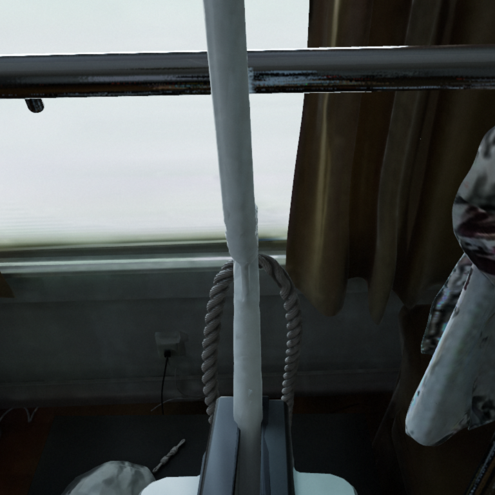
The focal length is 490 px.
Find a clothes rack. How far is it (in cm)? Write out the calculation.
Position in the image: (392, 63)
Edge pixels: (411, 45), (412, 90)
Apparent span = sqrt((412 - 411)**2 + (90 - 45)**2) = 45 px
Real span ~ 2.1 cm
Distance = focal length * real span / apparent span = 490 * 2.1 / 45 = 22.9 cm
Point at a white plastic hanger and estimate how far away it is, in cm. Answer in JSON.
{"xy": [220, 24], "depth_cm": 7.8}
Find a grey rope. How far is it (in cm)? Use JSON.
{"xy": [263, 260], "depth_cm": 33.1}
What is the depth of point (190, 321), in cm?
173.9
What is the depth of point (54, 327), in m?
1.728
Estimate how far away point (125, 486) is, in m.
1.195
